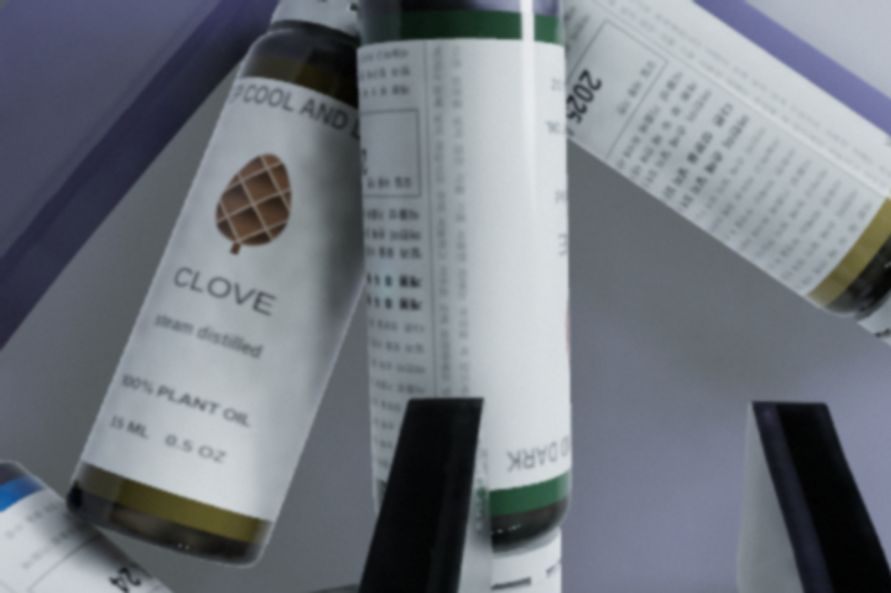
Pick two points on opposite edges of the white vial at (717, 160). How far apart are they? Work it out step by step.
Physical span ≈ 2.3 cm
Edges: (681, 214), (783, 64)
Span in the image = √((783 - 681)² + (214 - 64)²) = 181 px
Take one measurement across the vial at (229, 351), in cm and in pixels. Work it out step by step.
Physical span ≈ 6.3 cm
Edges: (156, 547), (346, 39)
Span in the image = √((346 - 156)² + (547 - 39)²) = 542 px
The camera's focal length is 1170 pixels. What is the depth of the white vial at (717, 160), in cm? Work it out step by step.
Distance = focal length × physical span / span in the image = 1170 × 2.3 / 181 = 14.9 cm
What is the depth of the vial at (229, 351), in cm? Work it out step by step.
Distance = focal length × physical span / span in the image = 1170 × 6.3 / 542 = 13.6 cm
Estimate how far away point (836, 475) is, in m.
0.098
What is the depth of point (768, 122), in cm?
14.5
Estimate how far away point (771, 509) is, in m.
0.097
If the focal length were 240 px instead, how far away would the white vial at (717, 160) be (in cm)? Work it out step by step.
Distance = focal length × physical span / span in the image = 240 × 2.3 / 181 = 3.0 cm
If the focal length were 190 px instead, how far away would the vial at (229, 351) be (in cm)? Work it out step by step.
Distance = focal length × physical span / span in the image = 190 × 6.3 / 542 = 2.2 cm
